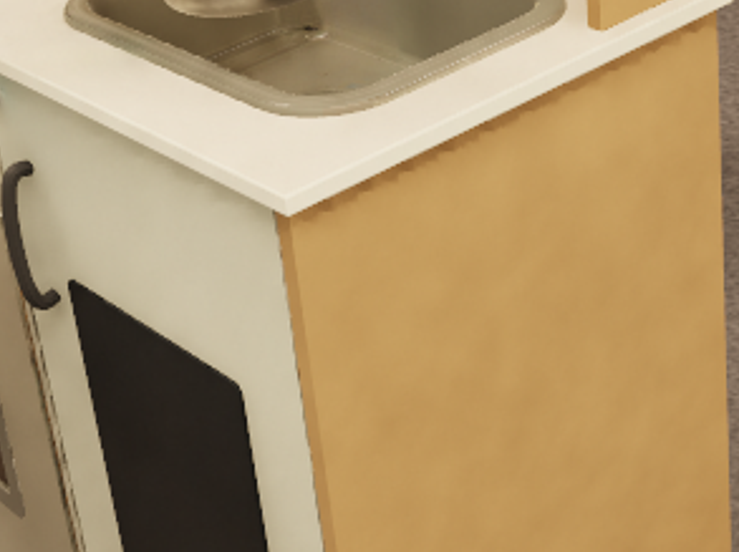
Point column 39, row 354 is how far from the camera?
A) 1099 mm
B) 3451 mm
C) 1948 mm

A) 1099 mm

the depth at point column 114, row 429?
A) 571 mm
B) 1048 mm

B) 1048 mm

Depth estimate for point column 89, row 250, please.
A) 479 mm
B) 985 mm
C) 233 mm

B) 985 mm

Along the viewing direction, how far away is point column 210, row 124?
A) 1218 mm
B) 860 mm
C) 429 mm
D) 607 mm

B) 860 mm

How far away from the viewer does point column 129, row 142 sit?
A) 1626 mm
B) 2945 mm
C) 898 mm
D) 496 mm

C) 898 mm

